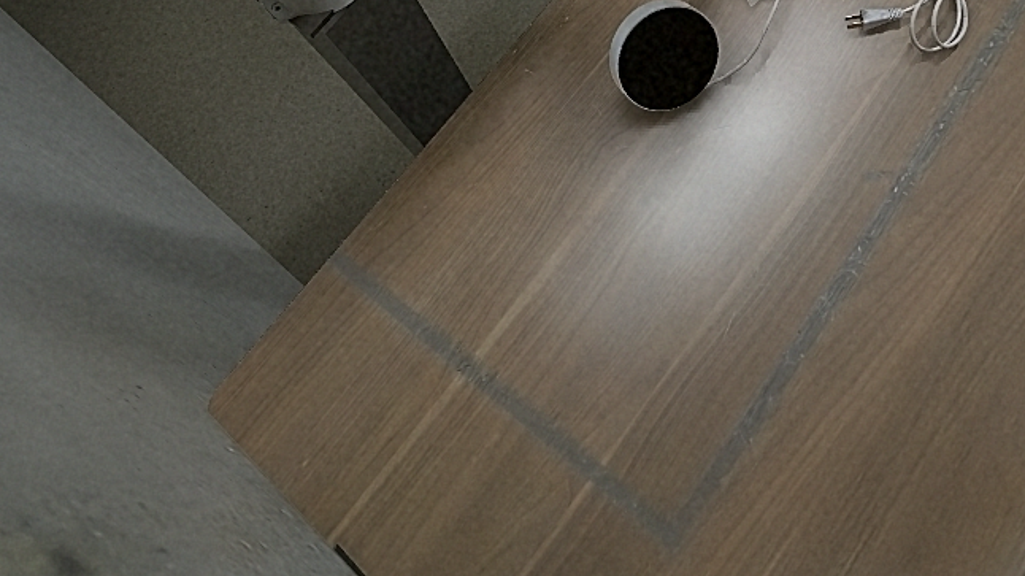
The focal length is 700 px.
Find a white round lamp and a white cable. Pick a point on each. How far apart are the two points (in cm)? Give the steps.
White round lamp: at (652, 75), depth ≈ 76.2 cm
White cable: at (868, 21), depth ≈ 78.9 cm
Offset across the image ≈ 25.7 cm
Depth offset = 78.9 − 76.2 = 2.7 cm
Straight-line distance = √(offset across the image² + depth offset²) = √(25.7² + 2.7²) = 25.8 cm
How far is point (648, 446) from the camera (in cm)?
68.8
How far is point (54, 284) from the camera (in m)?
0.782
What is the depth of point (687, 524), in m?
0.658
